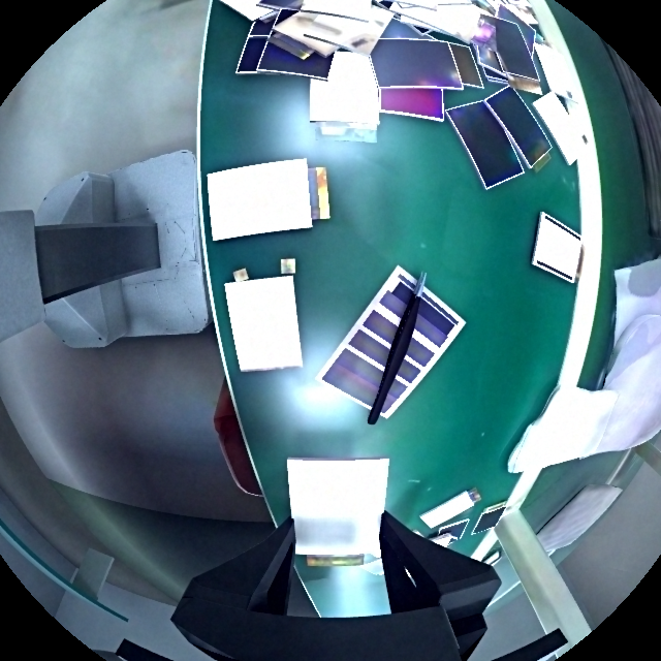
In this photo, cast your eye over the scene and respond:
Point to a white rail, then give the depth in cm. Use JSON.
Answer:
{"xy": [586, 293], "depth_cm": 18.8}

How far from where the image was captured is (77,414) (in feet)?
3.376

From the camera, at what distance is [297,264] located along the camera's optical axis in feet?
0.553

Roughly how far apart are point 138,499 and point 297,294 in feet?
6.572

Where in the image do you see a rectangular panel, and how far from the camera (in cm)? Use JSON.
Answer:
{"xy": [345, 527], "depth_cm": 11.1}

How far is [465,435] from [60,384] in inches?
70.00

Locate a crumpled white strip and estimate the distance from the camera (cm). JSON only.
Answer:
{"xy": [584, 427], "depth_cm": 22.2}

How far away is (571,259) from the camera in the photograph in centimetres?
17.2

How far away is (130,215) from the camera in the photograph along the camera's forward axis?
0.567 meters

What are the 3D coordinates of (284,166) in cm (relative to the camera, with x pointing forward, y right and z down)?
(14.5, -2.8, -9.9)

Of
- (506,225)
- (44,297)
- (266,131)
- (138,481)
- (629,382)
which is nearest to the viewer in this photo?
(266,131)

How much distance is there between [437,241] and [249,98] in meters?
0.159

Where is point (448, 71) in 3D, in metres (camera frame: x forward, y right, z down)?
(0.116, 0.081, -0.177)

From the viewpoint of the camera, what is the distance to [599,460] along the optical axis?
318 millimetres

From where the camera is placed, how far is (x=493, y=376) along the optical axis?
0.208 m

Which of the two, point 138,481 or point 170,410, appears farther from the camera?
point 138,481

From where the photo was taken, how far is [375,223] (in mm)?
163

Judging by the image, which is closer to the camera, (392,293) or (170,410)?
(392,293)

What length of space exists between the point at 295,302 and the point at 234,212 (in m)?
0.070

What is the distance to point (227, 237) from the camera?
0.512 ft
